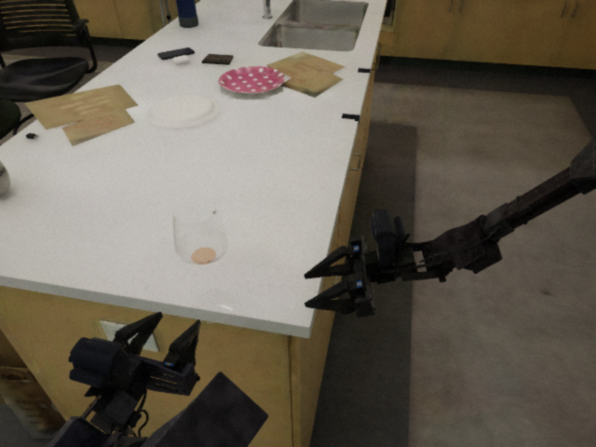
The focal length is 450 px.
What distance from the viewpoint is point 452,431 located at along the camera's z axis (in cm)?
155.8

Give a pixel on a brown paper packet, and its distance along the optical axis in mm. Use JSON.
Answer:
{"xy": [119, 98], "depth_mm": 1487}

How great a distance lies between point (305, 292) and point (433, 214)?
1.774 meters

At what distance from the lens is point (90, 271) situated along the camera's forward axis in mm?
892

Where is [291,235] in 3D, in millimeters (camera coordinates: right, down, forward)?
(-15, 25, 968)

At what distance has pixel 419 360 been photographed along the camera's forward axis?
177.0 centimetres

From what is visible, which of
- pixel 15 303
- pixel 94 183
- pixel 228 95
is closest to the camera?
pixel 15 303

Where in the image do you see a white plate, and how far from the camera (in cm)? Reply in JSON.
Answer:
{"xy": [197, 108], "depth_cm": 139.0}

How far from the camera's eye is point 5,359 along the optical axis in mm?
1393

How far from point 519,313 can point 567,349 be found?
221 mm

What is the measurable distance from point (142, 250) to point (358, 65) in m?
1.131

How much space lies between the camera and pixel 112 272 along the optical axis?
2.919 feet

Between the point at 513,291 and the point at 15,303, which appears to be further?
the point at 513,291

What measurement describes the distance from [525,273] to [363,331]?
0.856 metres

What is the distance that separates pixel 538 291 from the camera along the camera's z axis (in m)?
2.032

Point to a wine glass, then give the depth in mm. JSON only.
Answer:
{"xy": [200, 237], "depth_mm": 667}

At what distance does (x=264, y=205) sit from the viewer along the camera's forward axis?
41.27 inches

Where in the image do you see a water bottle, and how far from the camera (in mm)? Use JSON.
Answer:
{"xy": [189, 20], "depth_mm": 2020}

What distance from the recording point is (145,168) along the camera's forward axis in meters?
1.173

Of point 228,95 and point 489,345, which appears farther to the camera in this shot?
point 489,345

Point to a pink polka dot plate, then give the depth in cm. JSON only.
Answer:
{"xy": [237, 80], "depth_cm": 158.8}

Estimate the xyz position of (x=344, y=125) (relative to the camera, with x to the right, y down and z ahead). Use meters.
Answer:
(0.136, -0.290, 1.338)
